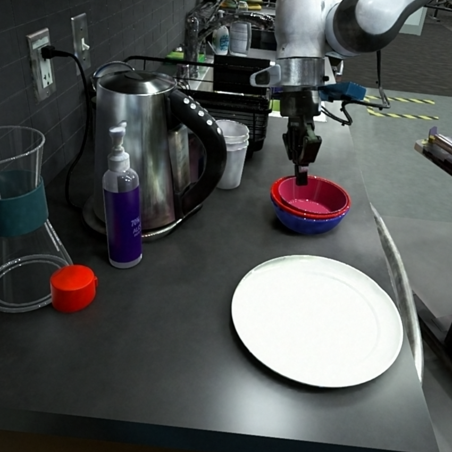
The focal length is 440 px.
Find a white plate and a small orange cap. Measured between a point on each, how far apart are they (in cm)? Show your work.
White plate: pixel (336, 319), depth ≈ 59.4 cm
Small orange cap: pixel (75, 291), depth ≈ 55.5 cm
Gap in the image plane ≈ 33.6 cm
Depth gap = 59.4 − 55.5 = 3.9 cm
Straight-line distance = √(gap in the image plane² + depth gap²) = √(33.6² + 3.9²) = 33.8 cm
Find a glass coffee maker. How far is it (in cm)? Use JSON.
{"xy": [9, 160], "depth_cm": 47.3}
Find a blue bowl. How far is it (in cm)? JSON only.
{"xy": [331, 223], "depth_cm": 74.1}
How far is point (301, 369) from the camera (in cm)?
51.5
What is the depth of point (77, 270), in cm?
58.5
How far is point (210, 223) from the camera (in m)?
0.763
